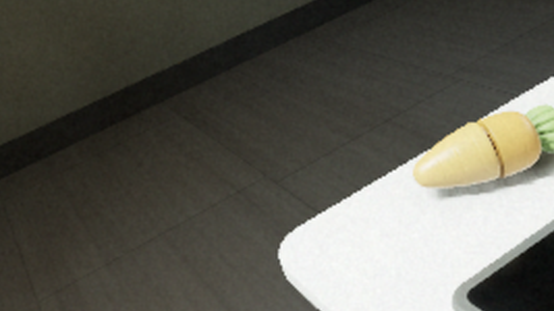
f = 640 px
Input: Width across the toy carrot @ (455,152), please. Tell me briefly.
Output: Close to 0.031 meters.
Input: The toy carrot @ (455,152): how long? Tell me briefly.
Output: Around 0.048 meters, longest side.
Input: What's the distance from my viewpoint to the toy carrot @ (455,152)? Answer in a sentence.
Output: I'd say 0.380 meters.
